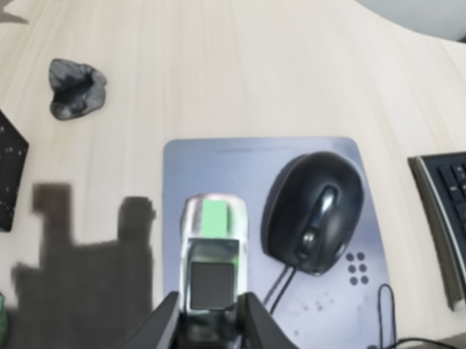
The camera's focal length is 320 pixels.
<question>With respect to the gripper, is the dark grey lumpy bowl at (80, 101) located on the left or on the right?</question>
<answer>left</answer>
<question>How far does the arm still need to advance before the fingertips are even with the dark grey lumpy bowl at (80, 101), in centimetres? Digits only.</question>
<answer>22.2</answer>
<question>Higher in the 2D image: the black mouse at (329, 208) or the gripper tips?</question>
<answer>The black mouse at (329, 208).</answer>
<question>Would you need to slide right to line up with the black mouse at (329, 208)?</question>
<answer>Yes.</answer>
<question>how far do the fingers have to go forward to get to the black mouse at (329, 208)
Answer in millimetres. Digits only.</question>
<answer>113</answer>
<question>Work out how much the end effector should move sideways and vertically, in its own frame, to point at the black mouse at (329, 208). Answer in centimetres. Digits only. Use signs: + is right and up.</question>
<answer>[8.0, -2.4]</answer>
